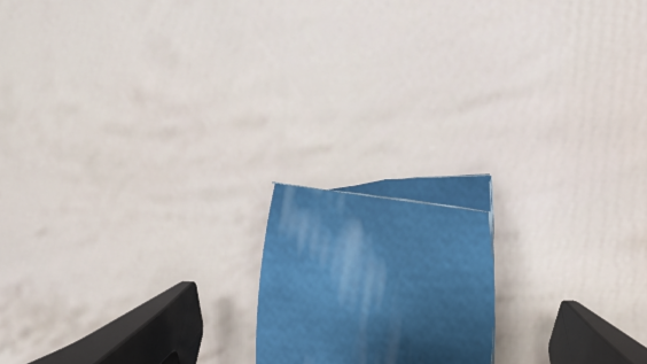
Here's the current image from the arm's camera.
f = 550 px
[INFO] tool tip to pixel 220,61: 0.068 meters
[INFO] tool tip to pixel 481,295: 0.024 meters
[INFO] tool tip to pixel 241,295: 0.037 meters
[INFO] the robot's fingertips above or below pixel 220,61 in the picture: below
